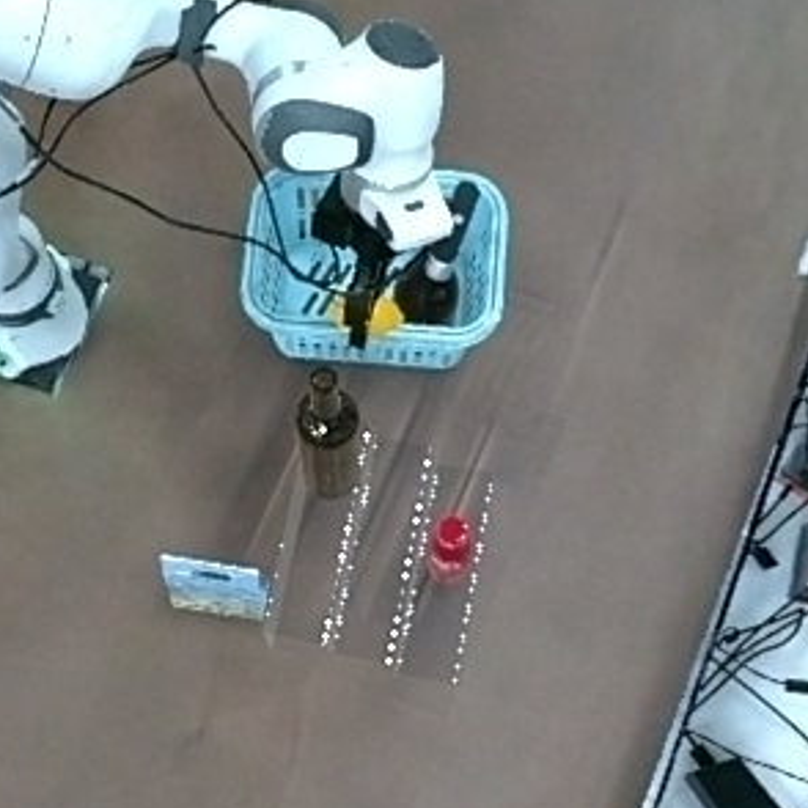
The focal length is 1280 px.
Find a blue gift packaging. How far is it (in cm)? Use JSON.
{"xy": [196, 595], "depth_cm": 163.6}
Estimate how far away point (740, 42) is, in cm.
184.1
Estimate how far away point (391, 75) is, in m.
1.14
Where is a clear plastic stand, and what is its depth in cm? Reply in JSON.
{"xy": [331, 564], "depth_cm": 153.7}
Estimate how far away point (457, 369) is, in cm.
174.6
